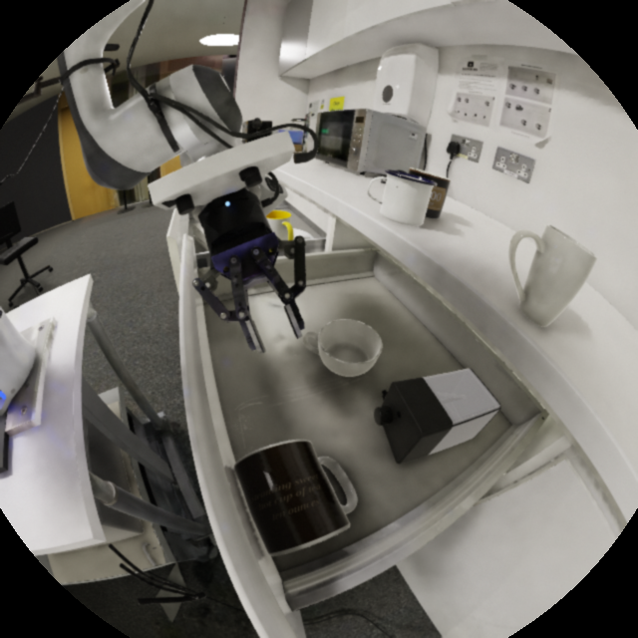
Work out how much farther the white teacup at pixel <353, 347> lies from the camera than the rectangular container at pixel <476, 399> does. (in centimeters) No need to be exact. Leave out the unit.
15

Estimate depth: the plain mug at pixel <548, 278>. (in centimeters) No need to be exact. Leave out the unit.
18

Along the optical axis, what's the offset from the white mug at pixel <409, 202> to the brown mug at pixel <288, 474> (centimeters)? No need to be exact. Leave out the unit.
-17

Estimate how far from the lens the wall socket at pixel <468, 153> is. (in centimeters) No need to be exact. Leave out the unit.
66

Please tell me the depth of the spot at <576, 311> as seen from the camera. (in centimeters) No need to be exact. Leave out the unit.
26

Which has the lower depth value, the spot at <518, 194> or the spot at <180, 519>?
spot at <180, 519>

